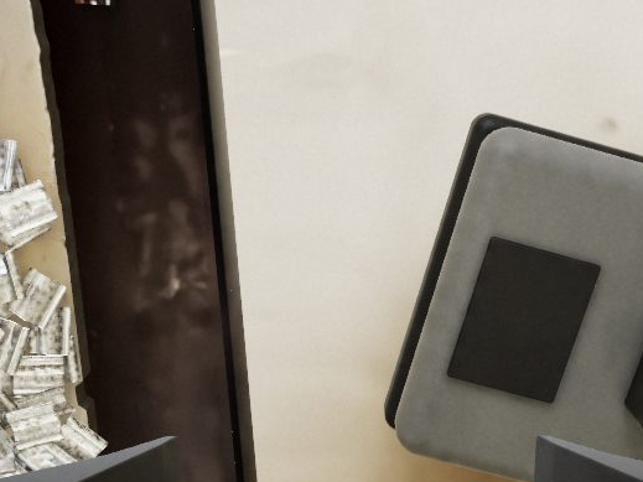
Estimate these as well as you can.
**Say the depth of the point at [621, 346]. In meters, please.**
The camera is 1.035 m from the point at [621, 346].

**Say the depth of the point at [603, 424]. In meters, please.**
The camera is 1.063 m from the point at [603, 424].

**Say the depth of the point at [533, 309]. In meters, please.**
The camera is 1.019 m from the point at [533, 309].

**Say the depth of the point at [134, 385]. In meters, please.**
The camera is 0.327 m from the point at [134, 385].

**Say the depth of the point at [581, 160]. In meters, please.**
The camera is 0.985 m from the point at [581, 160].

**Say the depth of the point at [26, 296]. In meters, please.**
The camera is 0.285 m from the point at [26, 296].

